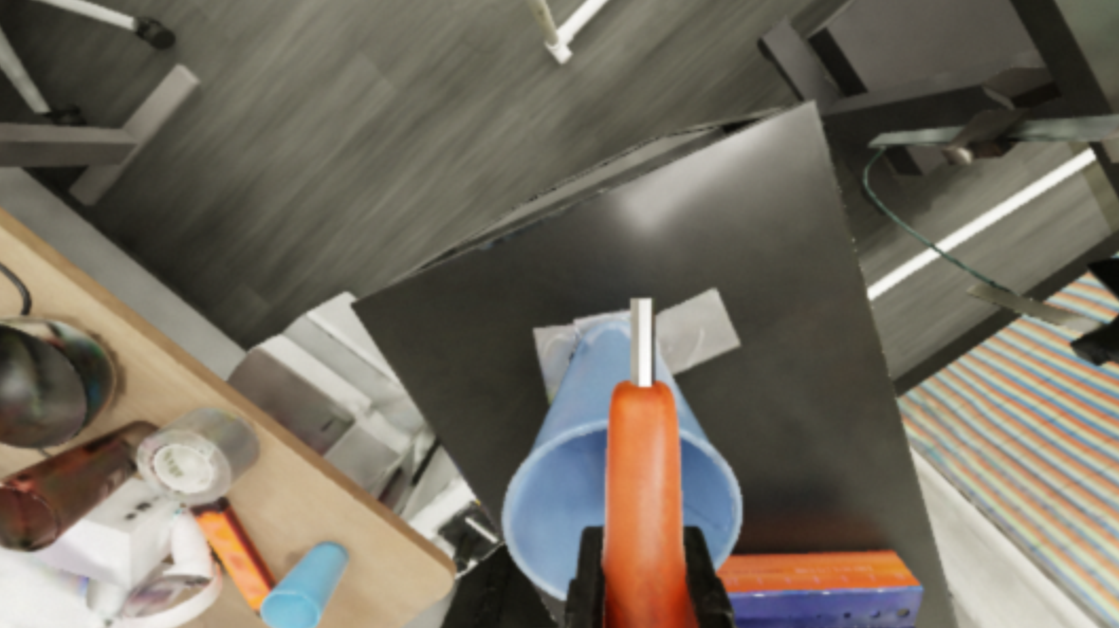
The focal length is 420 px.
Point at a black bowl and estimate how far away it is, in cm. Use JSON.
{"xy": [43, 400], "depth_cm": 54.1}
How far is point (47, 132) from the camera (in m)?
0.948
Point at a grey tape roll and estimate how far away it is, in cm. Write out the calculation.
Position in the image: (225, 445)
Edges: (176, 418), (223, 494)
Size in the image = √((223 − 176)² + (494 − 418)²) = 89 px
Real size ≈ 11.5 cm
Distance from the camera = focal length × real size ÷ size in the image = 420 × 11.5 ÷ 89 = 54.3 cm
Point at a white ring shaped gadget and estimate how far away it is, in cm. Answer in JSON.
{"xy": [182, 544], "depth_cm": 57.9}
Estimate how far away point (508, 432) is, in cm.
30.2
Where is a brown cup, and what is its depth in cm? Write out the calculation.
Position in the image: (15, 512)
Edges: (54, 454), (82, 517)
Size in the image = √((82 − 54)² + (517 − 454)²) = 69 px
Real size ≈ 7.9 cm
Distance from the camera = focal length × real size ÷ size in the image = 420 × 7.9 ÷ 69 = 48.1 cm
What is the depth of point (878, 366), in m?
0.295
